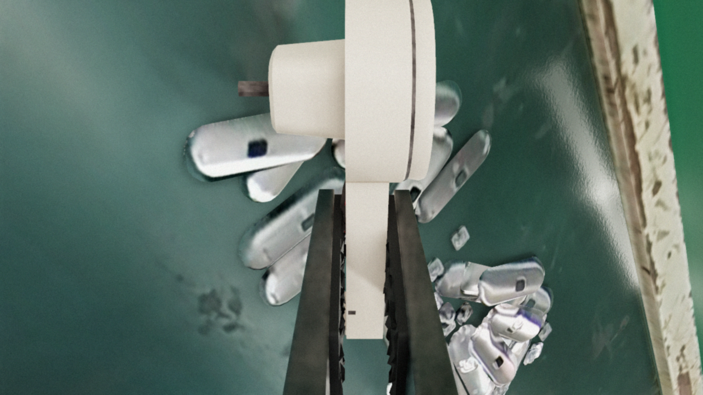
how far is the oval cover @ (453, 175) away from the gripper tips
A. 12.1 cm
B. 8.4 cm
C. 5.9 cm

A.

